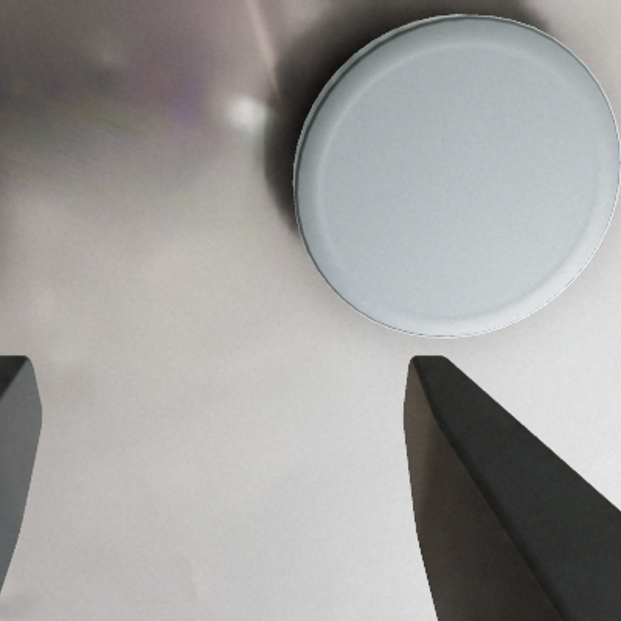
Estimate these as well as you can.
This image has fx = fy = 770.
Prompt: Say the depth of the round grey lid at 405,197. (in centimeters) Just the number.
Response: 15.1

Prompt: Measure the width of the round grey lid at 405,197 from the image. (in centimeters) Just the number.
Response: 6.3

